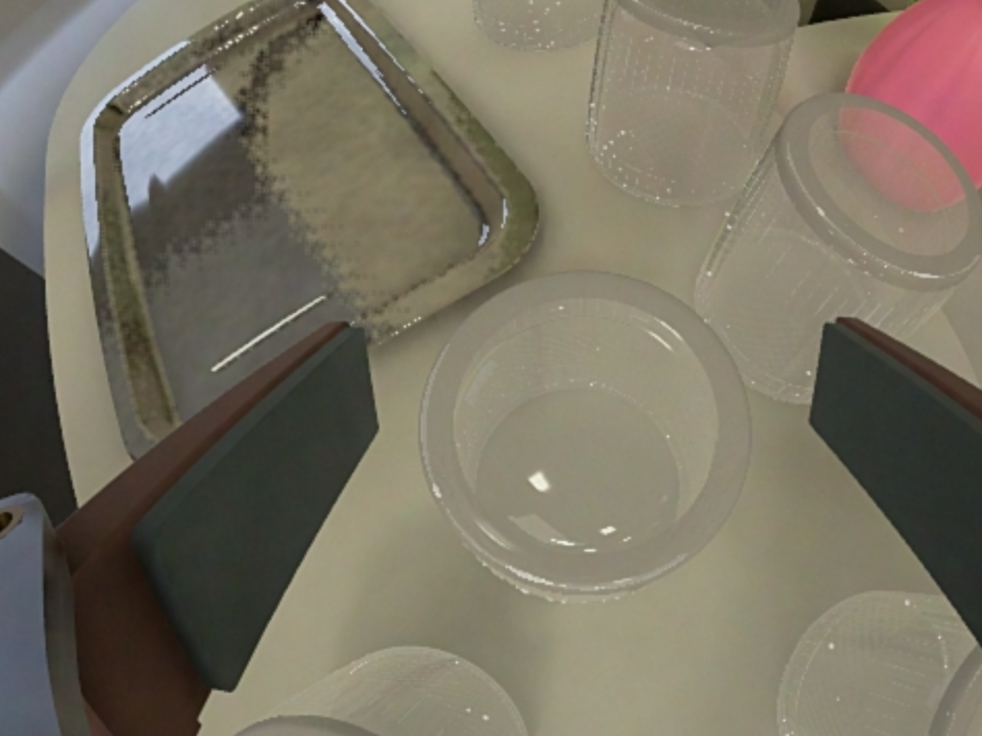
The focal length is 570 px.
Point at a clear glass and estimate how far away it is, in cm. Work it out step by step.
Position in the image: (583, 403)
Edges: (461, 539), (710, 325)
Span in pixels = sqrt((710 - 461)^2 + (539 - 325)^2) = 328 px
Actual span ≈ 6.8 cm
Depth = focal length * actual span / span in pixels = 570 * 6.8 / 328 = 11.8 cm
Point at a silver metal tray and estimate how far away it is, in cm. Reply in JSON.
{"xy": [303, 152], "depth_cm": 23.9}
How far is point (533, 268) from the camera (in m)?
0.22
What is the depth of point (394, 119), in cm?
24.2
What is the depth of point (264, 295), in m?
0.22
